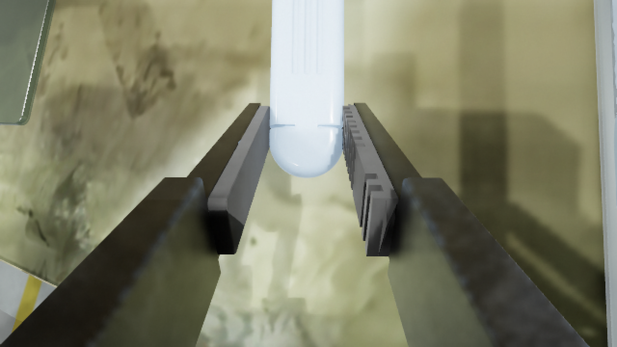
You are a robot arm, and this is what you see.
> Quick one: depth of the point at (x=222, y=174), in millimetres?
About 53mm
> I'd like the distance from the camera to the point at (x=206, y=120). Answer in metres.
About 0.225m
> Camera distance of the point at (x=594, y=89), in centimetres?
About 15.9cm
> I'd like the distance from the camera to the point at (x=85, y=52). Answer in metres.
About 0.272m
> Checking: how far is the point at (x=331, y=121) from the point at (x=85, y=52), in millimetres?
About 295mm
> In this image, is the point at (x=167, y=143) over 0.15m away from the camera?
Yes
